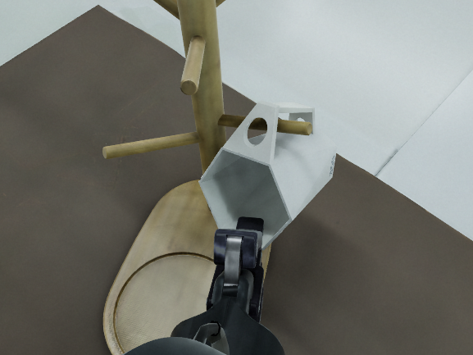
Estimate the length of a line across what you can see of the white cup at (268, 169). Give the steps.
Real span ≈ 8.0 cm
Edge pixels: (229, 138), (309, 202)
Span in the image = √((309 − 229)² + (202 − 138)²) = 102 px
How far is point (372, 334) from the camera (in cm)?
47.2
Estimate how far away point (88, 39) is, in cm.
68.0
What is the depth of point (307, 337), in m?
0.467
